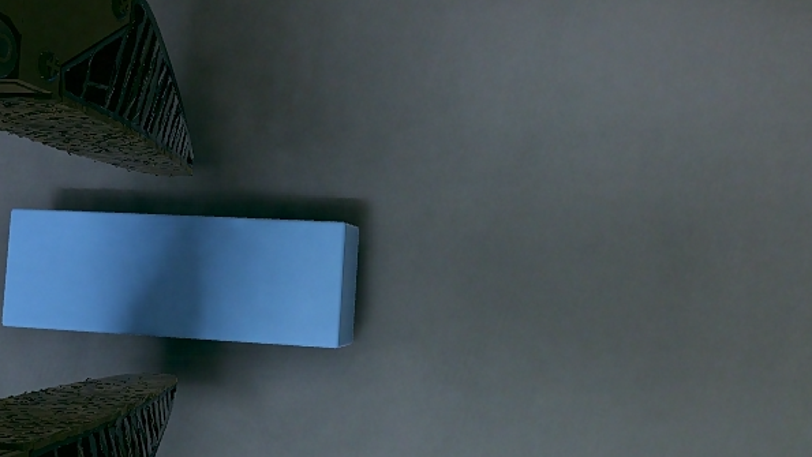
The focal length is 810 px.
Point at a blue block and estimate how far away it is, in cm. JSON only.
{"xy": [292, 293], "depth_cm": 18.4}
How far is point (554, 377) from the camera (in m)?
0.188
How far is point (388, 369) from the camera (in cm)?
19.5
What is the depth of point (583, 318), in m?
0.188
